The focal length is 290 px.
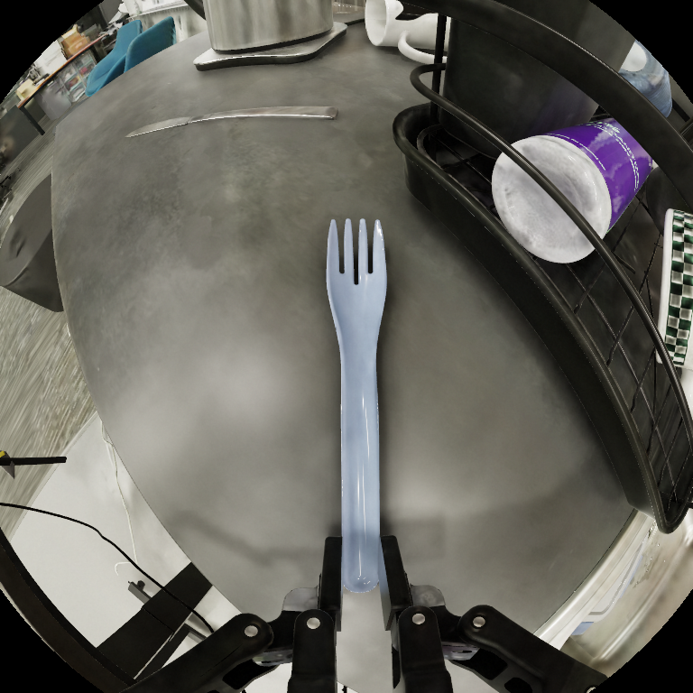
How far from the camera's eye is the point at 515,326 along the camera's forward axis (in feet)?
0.458

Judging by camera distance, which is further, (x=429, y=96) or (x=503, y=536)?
(x=503, y=536)

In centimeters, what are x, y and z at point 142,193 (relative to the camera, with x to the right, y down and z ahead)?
(-15.3, -11.5, 15.9)

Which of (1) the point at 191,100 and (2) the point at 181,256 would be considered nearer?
(2) the point at 181,256

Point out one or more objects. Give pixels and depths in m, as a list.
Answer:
- blue fork [365, 308]: 0.129 m
- silver knife [242, 114]: 0.174 m
- black tray [519, 266]: 0.103 m
- black dish rack [554, 195]: 0.064 m

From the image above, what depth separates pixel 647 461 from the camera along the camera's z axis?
0.074 m

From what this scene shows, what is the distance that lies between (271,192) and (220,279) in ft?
0.206

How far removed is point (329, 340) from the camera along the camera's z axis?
136mm

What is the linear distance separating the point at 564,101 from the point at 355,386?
6.47 inches

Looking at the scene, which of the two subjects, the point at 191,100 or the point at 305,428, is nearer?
the point at 305,428

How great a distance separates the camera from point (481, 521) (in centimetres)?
11.7

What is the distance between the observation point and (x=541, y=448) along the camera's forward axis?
12.5 centimetres

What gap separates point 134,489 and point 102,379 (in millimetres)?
1188

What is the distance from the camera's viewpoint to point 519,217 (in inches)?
3.57

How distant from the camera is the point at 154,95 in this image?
7.90 inches

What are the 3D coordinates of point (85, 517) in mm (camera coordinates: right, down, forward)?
(-1255, 821, 818)

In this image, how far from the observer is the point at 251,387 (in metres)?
0.131

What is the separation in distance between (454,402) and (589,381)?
0.068m
